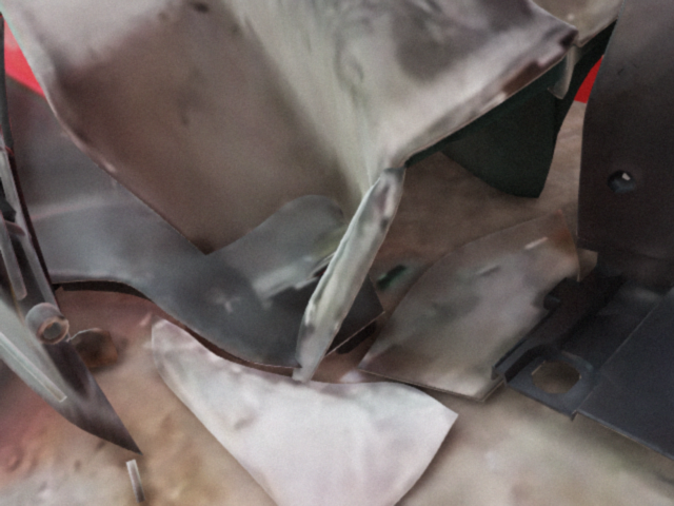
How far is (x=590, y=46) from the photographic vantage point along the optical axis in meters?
0.392

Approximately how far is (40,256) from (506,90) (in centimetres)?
28.4

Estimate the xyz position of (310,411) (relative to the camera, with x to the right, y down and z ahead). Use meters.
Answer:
(-0.014, 0.082, 0.376)

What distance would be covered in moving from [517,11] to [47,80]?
0.222 metres

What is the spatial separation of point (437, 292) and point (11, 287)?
0.785 feet

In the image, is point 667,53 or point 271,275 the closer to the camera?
point 667,53

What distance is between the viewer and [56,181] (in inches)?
18.06

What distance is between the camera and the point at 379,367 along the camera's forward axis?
0.392m

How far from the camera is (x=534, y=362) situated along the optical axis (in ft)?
1.195

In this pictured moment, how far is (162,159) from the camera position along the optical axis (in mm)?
386

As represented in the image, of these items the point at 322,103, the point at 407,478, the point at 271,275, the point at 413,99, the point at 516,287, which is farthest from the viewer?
the point at 516,287

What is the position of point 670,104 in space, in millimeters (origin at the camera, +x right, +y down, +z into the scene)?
(163, -72, 354)

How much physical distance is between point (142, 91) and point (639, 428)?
0.938 ft

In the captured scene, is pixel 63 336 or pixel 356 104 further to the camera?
pixel 63 336

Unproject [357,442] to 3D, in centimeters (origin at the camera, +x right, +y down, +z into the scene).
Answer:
(1.0, 9.1, 34.9)

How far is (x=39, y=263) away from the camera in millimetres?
410

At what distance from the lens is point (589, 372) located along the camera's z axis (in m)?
0.356

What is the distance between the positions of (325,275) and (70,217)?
0.183 metres

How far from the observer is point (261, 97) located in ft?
1.330

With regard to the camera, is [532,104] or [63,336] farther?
[532,104]

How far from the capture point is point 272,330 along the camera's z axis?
379 mm

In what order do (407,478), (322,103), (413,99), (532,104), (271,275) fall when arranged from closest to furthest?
1. (413,99)
2. (407,478)
3. (322,103)
4. (271,275)
5. (532,104)

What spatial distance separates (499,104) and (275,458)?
194 millimetres
